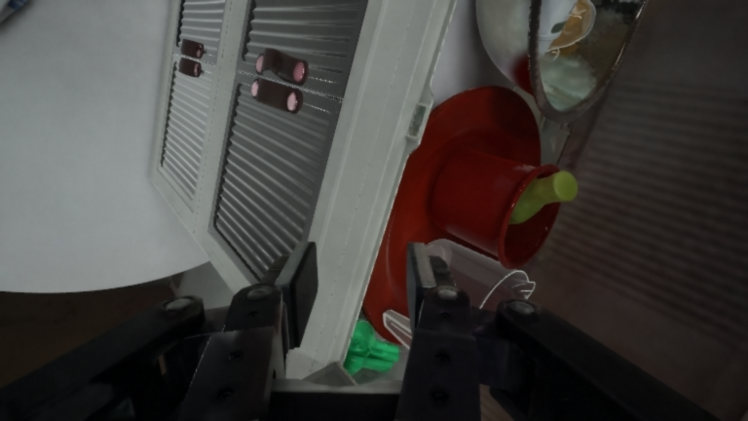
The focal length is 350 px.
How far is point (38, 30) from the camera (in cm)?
49.7
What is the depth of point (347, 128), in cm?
25.1
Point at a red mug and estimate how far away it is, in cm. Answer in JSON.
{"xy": [459, 188], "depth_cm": 29.1}
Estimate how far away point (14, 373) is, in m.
0.889
